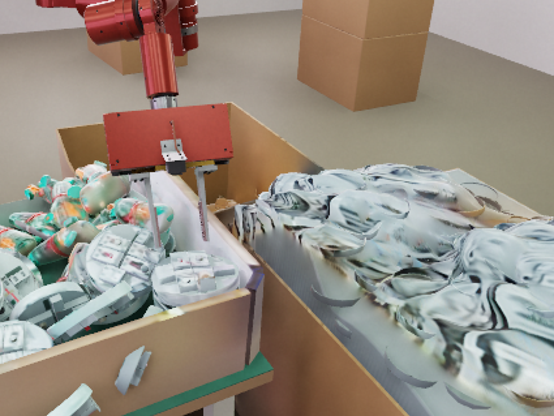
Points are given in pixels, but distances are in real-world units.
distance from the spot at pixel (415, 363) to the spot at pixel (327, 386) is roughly 0.8 feet
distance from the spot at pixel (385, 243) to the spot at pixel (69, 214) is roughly 2.0 feet
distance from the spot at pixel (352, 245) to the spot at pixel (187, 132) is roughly 1.7 feet
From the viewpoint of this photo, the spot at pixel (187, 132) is 2.6 feet away.
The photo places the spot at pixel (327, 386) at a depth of 4.0 feet.
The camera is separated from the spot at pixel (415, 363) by 3.4 feet.
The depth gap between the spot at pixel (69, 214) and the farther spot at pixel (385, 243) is 0.8 feet.
